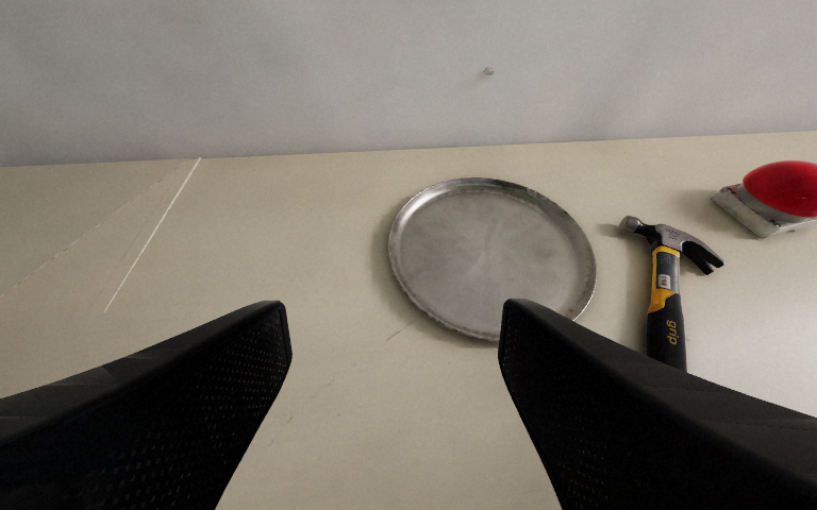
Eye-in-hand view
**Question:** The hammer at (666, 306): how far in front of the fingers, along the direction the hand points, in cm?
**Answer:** 19.6 centimeters.

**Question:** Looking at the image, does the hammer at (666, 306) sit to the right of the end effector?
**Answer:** Yep.

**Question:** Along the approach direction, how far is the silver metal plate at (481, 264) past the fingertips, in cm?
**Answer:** 26.5 centimeters.

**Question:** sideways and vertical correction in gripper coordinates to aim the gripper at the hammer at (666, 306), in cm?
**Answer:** 28.2 centimeters right and 9.6 centimeters down.

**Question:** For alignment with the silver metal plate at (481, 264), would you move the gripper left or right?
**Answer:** Right.

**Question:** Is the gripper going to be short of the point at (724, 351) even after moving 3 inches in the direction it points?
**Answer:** Yep.

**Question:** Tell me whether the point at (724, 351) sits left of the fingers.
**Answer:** Nope.

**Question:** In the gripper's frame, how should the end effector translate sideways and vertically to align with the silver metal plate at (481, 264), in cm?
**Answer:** 9.8 centimeters right and 7.2 centimeters down.

